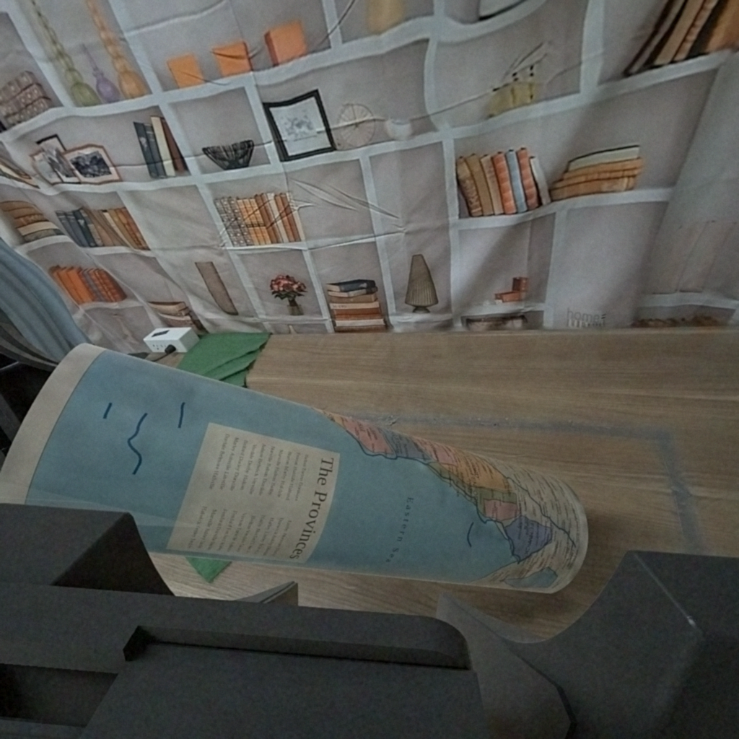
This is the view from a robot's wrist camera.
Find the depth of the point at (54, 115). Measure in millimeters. approximately 775mm
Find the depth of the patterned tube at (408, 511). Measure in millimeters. approximately 285mm
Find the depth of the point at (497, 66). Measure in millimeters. approximately 547mm
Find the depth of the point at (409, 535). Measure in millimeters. approximately 286mm
